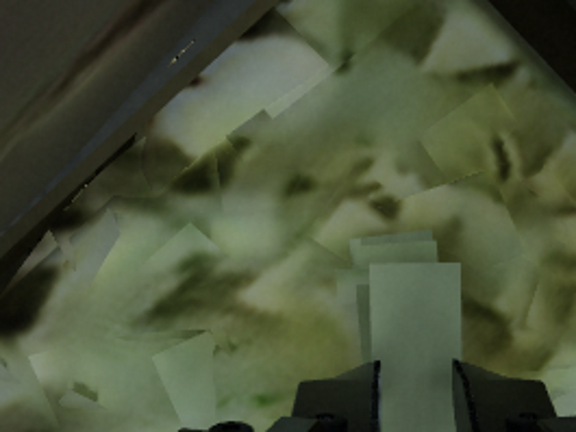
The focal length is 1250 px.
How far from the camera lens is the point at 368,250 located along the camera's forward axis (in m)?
0.256

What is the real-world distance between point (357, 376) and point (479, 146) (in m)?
0.070

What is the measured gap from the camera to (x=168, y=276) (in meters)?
0.270

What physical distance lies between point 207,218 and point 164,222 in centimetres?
1.2

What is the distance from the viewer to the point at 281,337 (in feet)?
0.859

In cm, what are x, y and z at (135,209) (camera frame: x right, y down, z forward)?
(-3.3, -0.2, 27.4)

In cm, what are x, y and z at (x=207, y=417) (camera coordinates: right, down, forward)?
(-1.7, 4.3, 27.1)

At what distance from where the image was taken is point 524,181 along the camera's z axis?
10.36 inches

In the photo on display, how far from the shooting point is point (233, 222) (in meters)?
0.263

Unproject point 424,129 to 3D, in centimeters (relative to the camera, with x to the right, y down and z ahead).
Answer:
(2.9, -1.8, 26.3)

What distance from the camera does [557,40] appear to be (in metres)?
0.298

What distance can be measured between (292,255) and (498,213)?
0.044 meters

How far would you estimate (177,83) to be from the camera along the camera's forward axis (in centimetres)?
23.8

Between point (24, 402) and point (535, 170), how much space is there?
0.415 feet

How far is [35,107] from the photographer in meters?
0.300

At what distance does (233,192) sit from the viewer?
0.265 metres
